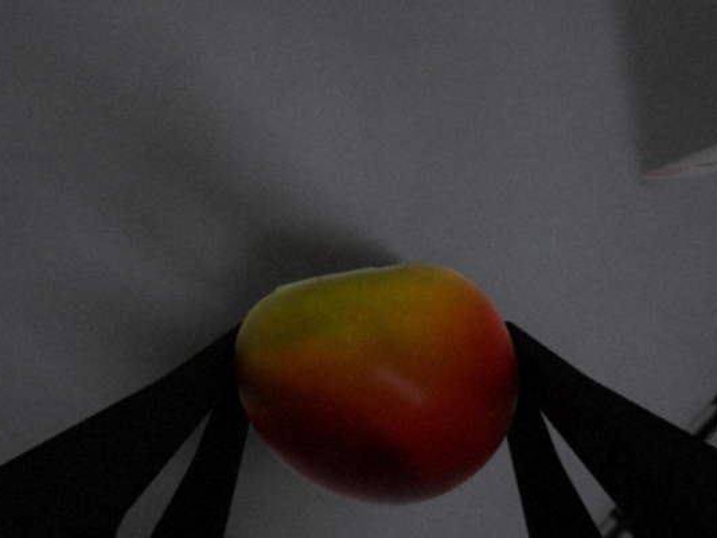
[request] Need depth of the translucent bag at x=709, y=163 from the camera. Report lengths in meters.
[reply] 0.16
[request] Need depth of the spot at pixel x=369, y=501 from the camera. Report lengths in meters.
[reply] 0.09
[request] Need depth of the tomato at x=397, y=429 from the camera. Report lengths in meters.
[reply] 0.07
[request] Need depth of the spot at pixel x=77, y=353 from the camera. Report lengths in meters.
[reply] 0.15
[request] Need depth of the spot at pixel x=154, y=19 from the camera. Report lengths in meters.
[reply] 0.13
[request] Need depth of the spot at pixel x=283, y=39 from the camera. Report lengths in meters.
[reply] 0.14
